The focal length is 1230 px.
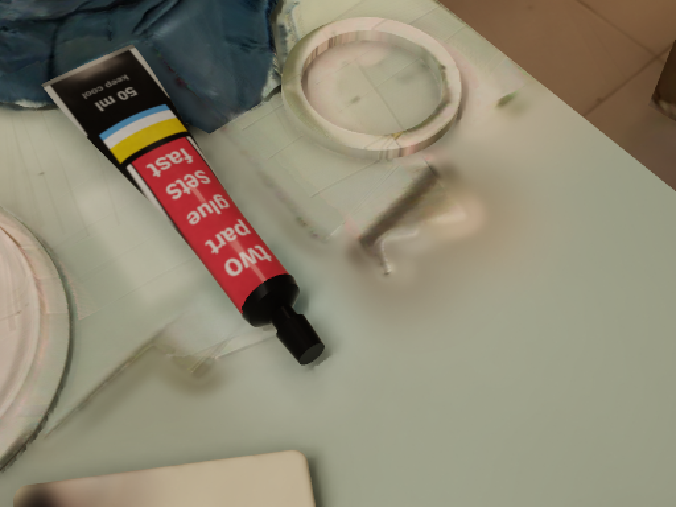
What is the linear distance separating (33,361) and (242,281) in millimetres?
97

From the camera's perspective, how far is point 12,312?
0.55m

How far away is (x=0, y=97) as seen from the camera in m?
0.62

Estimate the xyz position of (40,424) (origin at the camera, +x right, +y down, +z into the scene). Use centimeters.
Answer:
(-12.7, 7.3, 52.6)

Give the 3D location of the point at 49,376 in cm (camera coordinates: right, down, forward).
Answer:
(-12.5, 5.4, 53.5)

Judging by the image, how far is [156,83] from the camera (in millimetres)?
622

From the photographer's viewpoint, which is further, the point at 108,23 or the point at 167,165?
the point at 108,23

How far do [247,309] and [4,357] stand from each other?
0.11 m

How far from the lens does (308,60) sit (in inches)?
25.87

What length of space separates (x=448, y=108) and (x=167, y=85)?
145 mm

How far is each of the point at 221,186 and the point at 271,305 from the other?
0.07m

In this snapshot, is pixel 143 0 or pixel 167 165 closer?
pixel 167 165

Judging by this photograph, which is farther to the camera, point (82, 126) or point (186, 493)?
point (82, 126)

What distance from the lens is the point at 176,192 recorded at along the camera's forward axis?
57.5cm

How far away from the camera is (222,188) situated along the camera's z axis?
583mm

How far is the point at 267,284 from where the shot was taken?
54.2 centimetres

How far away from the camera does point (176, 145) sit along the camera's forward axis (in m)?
0.59
